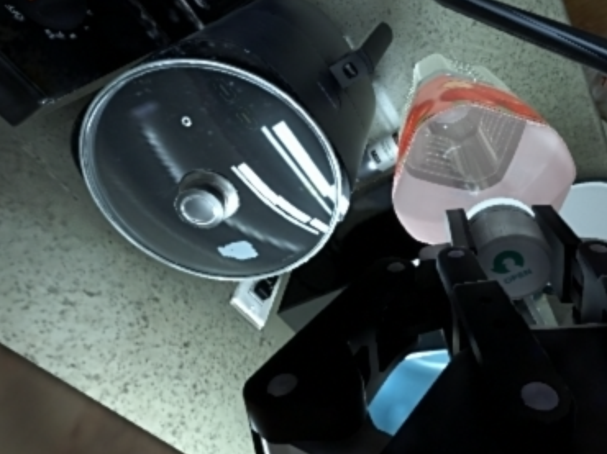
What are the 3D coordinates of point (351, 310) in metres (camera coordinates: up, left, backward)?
(-0.020, -0.016, -0.101)

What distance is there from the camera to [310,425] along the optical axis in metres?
0.079

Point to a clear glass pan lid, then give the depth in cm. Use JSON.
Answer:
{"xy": [260, 204], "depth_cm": 43.2}

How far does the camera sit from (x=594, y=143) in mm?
581

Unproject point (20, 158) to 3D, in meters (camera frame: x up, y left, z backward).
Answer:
(0.080, 0.266, -0.483)

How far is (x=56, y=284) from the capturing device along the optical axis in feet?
1.537

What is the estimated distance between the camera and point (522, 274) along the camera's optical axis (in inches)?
5.06

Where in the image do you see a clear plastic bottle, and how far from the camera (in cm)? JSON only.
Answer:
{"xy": [489, 151], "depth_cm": 15.3}

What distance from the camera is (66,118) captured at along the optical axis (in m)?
0.536

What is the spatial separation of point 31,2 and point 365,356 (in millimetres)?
426

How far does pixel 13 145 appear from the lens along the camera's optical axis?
0.482m

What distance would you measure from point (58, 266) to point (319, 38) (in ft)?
1.252

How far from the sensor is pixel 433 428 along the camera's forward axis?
0.069 meters

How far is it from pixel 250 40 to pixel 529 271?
349 mm

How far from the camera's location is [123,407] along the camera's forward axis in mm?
477
